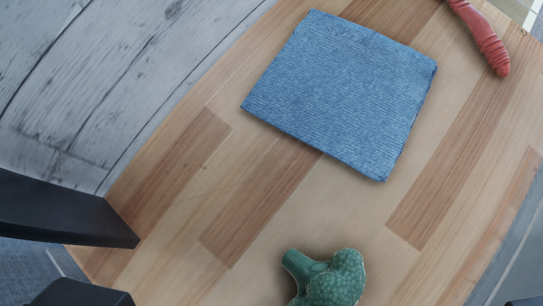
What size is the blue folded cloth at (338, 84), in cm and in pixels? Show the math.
True size: about 10.8 cm
Edge pixels: (278, 52), (413, 125)
Size in pixels = sqrt((413 - 278)^2 + (125 - 52)^2) = 153 px
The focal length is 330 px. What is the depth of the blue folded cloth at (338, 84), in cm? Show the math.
Distance = focal length * true size / size in pixels = 330 * 10.8 / 153 = 23.3 cm
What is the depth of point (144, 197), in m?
0.211
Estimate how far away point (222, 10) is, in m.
0.201
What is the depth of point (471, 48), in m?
0.237
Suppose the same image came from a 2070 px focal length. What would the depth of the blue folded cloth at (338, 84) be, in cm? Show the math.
Distance = focal length * true size / size in pixels = 2070 * 10.8 / 153 = 146.1 cm
